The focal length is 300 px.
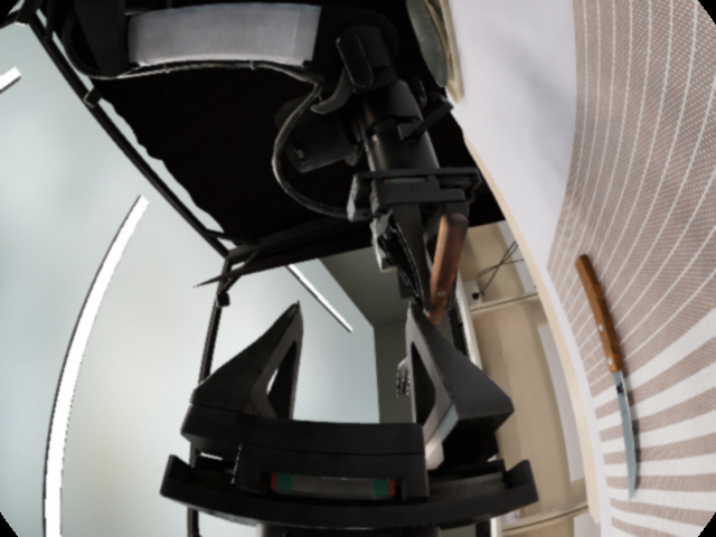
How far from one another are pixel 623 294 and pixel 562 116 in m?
0.139

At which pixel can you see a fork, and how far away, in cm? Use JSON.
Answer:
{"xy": [452, 223], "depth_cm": 16.5}

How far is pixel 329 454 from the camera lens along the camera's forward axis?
63 millimetres

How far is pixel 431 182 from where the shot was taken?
0.664 ft

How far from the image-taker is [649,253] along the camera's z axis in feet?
0.365

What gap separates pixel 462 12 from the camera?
0.260m

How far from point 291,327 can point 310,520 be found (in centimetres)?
8.3

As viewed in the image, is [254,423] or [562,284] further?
[562,284]

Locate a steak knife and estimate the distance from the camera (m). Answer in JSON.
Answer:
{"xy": [585, 274], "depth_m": 0.187}

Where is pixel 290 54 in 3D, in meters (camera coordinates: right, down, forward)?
(-0.053, -0.169, 0.189)

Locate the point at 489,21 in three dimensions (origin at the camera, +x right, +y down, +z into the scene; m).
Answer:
(0.134, -0.251, 0.209)

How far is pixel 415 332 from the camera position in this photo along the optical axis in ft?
0.404

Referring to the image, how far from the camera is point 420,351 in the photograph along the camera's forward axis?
0.115m

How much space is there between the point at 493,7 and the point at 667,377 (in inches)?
12.76

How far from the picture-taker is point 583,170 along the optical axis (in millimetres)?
165

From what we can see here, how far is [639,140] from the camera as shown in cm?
9.5

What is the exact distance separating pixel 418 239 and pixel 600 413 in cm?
23.1

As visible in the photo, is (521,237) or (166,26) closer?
(166,26)

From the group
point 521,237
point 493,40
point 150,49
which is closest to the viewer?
point 150,49
